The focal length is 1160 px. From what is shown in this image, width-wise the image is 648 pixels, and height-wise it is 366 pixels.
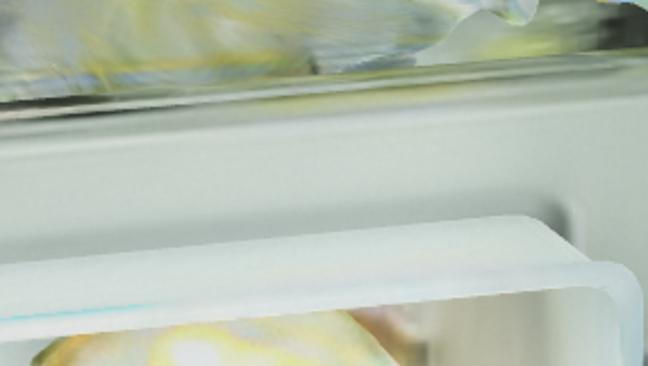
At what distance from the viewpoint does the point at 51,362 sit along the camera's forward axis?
22.1cm

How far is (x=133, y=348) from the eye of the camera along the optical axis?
0.220 m

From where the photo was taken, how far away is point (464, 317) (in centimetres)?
23.3

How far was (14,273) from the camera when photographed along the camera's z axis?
0.213 m

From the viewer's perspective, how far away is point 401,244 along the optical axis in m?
0.214

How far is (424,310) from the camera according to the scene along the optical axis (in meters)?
0.232
